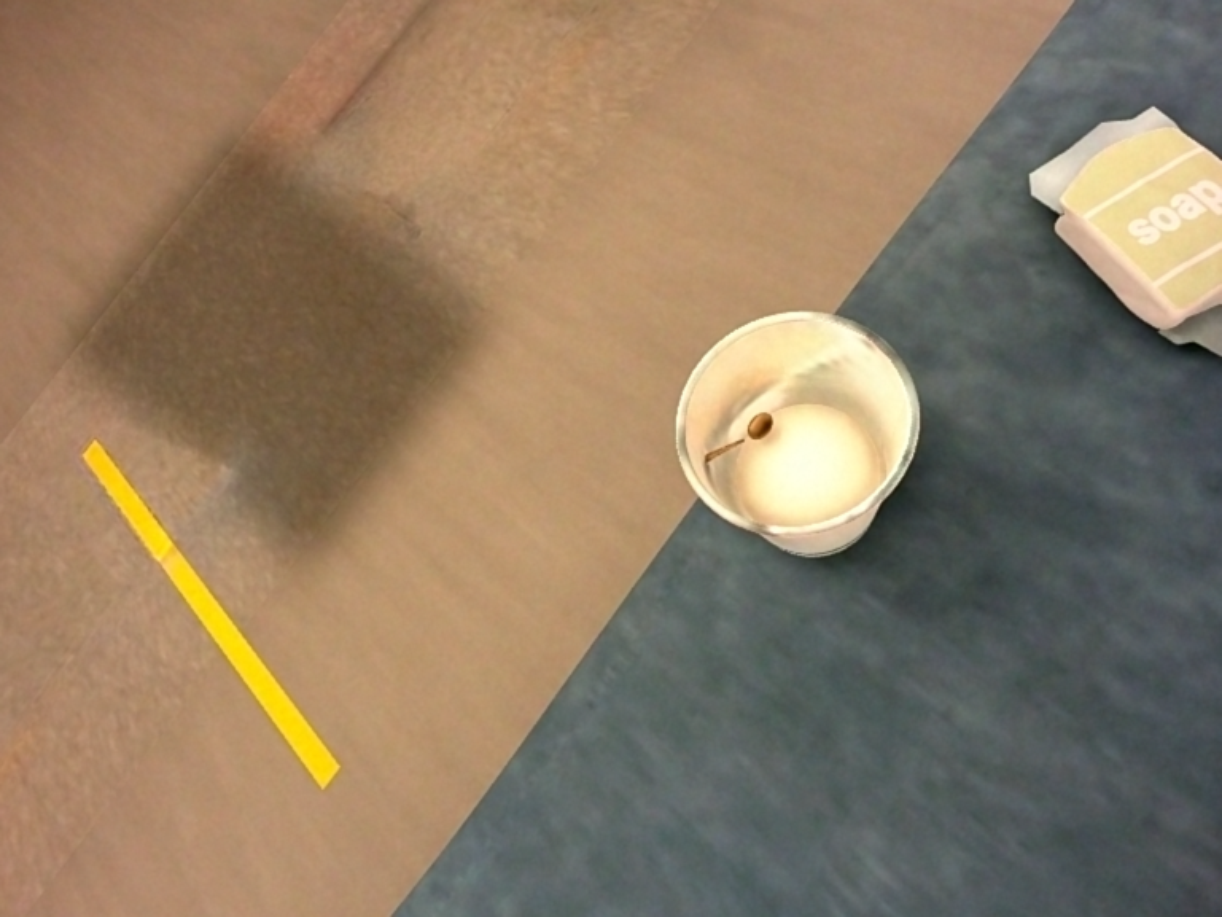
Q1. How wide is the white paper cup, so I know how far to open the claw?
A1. Just about 7.5 cm.

